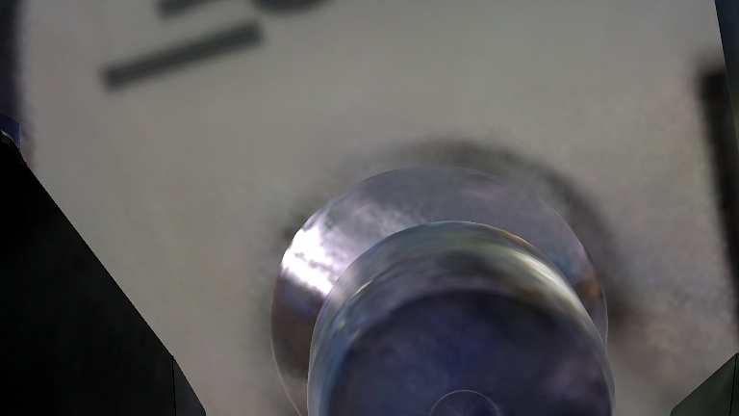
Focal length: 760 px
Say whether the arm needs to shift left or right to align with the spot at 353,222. left
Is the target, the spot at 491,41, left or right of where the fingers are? right
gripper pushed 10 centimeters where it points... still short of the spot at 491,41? nope
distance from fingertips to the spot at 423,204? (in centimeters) 4.3
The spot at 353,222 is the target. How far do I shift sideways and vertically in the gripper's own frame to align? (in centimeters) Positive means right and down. (-1.1, -1.3)
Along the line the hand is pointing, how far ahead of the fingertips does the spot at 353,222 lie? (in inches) 1.6
